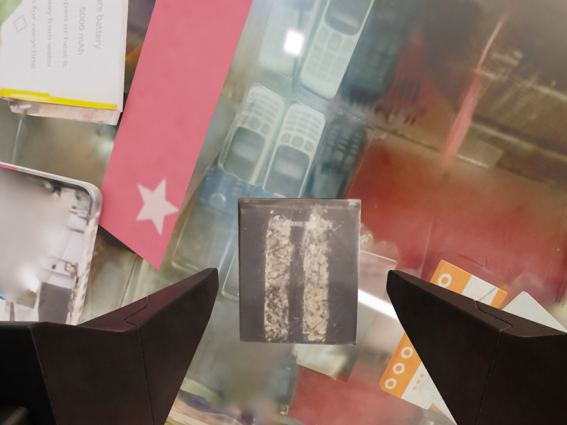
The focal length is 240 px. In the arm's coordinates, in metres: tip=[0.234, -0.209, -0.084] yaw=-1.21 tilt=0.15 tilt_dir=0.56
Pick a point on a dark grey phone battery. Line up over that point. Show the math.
Dark grey phone battery: at (295, 261)
Spot straight below the gripper: (301, 272)
Offset right in the picture ≈ -0.003 m
Offset up in the picture ≈ 0.006 m
Picture right, in the arm's axes = (cos(yaw), sin(yaw)) = (cos(-1.21), sin(-1.21)) = (0.353, -0.936)
Picture up, in the arm's axes = (-sin(yaw), cos(yaw)) = (0.936, 0.353)
Move = offset right × picture right + offset up × picture up = -0.003 × (0.353, -0.936) + 0.006 × (0.936, 0.353) = (0.005, 0.005) m
Goal = tip + move = (0.234, -0.209) + (0.005, 0.005) = (0.239, -0.204) m
Length of the move = √(0.005² + 0.005²) = 0.007 m
Lined up already (within 0.02 m)? 0.007 < 0.02, so yes
